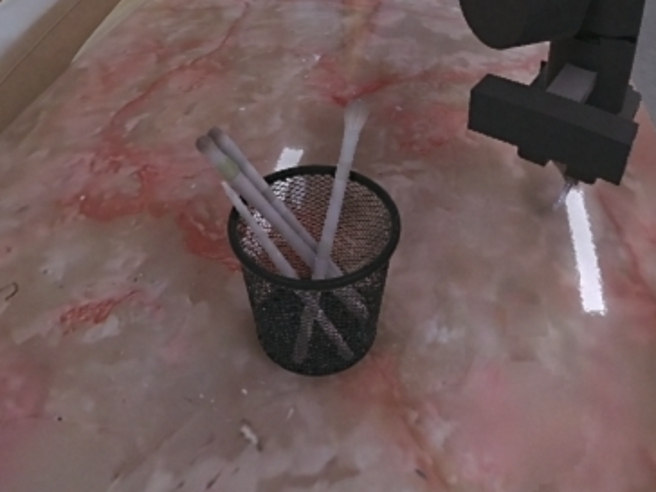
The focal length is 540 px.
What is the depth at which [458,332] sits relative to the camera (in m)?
0.335

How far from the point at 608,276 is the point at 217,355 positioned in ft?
0.939

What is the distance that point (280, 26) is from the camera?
65.4 centimetres

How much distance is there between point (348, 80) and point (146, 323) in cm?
34.3

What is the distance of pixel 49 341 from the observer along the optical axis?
32.6 cm

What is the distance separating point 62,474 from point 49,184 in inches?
10.97

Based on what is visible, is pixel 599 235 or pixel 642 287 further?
pixel 599 235

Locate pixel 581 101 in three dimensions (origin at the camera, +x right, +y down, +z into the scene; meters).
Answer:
(0.139, -0.077, 0.263)

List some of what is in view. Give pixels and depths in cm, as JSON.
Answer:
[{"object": "makeup brush", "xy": [244, 188], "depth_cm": 27.0}, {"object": "black mesh holder", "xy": [260, 271], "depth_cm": 24.5}]

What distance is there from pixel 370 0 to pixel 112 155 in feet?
1.484

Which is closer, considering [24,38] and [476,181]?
[476,181]

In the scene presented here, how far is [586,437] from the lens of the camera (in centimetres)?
28.1

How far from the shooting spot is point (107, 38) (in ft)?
2.151

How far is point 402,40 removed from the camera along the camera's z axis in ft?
2.040

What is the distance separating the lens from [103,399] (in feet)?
0.982

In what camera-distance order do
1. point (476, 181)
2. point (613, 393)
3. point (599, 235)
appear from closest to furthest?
point (613, 393), point (599, 235), point (476, 181)

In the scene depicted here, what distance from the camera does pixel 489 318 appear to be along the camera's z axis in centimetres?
34.3

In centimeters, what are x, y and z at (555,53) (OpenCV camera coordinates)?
(14.4, -11.9, 29.9)
